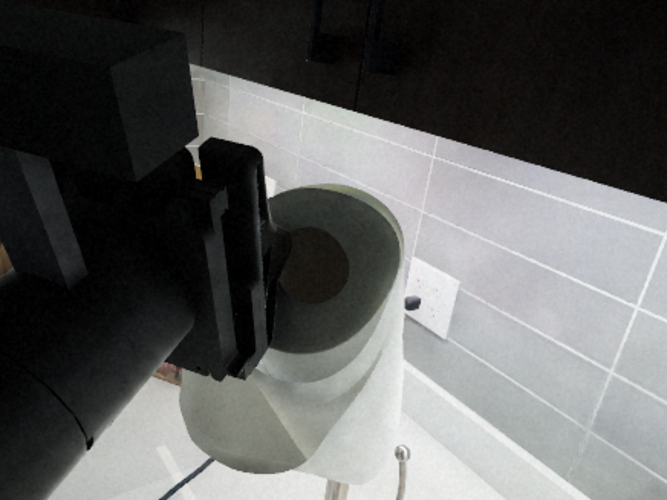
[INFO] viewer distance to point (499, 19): 43 centimetres
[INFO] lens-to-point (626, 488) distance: 72 centimetres
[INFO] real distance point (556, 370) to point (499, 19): 56 centimetres
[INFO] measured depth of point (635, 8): 35 centimetres
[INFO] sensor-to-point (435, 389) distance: 98 centimetres
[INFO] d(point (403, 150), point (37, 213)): 91 centimetres
